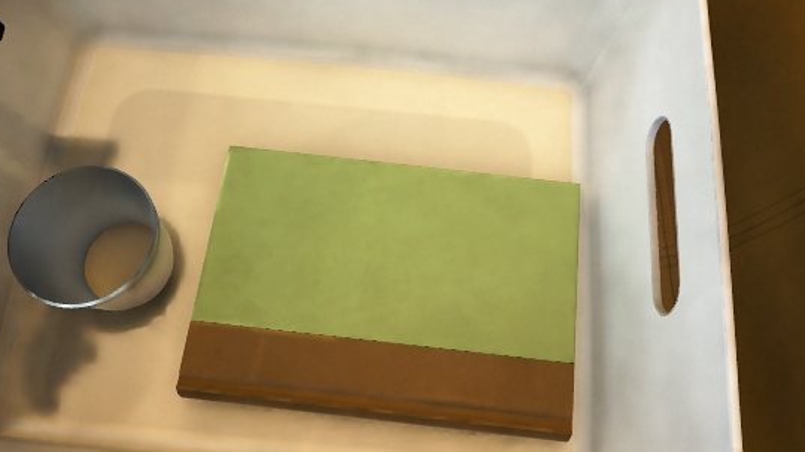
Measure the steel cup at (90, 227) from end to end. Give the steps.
Physical span ≈ 7.8 cm
Opposite edges: (90, 165), (90, 307)
Span in the image = 307 - 165 = 142 px
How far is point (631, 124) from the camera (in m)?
0.384
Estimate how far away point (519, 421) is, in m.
0.372
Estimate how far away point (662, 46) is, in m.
0.353
